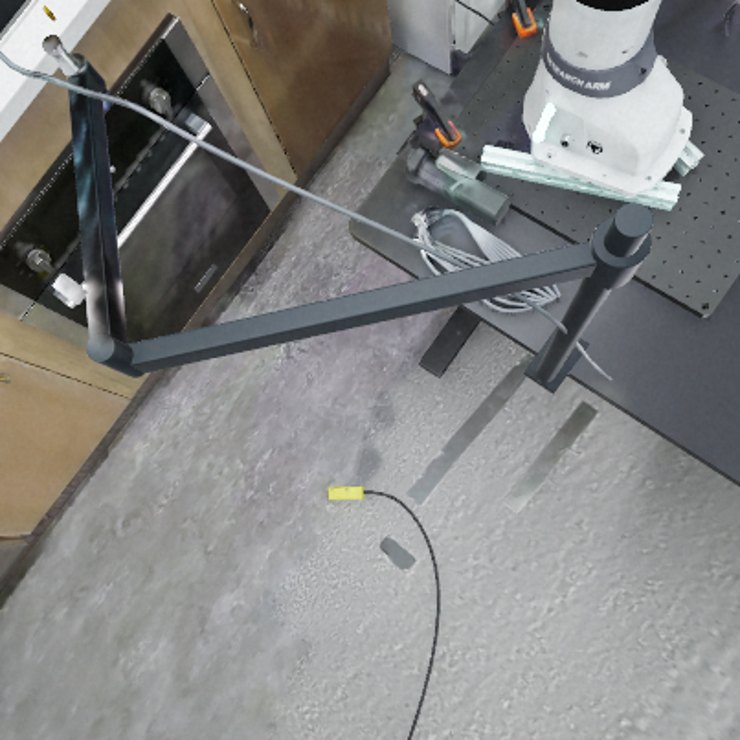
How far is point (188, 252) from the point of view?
1.420m

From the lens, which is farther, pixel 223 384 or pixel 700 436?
pixel 223 384

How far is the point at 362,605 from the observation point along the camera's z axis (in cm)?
147.9

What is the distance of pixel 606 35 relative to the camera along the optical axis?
0.654m

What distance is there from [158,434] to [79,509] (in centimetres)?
31.4

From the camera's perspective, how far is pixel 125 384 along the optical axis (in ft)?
5.067

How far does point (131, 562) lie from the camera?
159.8 cm

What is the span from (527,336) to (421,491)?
0.787m

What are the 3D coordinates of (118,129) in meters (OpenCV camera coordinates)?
(-0.441, -0.416, 1.079)

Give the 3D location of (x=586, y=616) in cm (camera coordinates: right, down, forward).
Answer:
(53.6, 61.2, 139.5)

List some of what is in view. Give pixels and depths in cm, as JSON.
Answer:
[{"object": "grey-green cylinder", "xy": [483, 202], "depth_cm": 86.0}]

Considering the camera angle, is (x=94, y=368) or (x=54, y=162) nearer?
(x=54, y=162)

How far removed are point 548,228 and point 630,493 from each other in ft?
2.869

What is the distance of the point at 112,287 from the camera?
498 mm

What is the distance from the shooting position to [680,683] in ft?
4.358

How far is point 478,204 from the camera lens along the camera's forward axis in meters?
0.862

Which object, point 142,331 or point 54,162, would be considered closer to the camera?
point 54,162

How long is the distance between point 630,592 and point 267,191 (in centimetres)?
135.5
